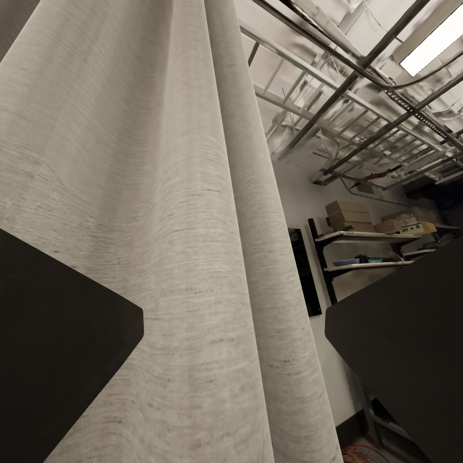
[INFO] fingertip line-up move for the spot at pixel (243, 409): 7 millimetres right, then 79 millimetres down
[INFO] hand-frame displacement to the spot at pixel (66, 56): 186 millimetres left, then 221 millimetres up, then 139 millimetres forward
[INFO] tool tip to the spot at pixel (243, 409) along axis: 32 millimetres
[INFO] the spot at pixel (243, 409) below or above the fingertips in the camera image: below
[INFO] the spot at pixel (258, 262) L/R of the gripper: right
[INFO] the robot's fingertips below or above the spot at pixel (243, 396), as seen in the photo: above
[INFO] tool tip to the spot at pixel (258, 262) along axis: 153 millimetres
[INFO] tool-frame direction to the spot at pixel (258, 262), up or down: down
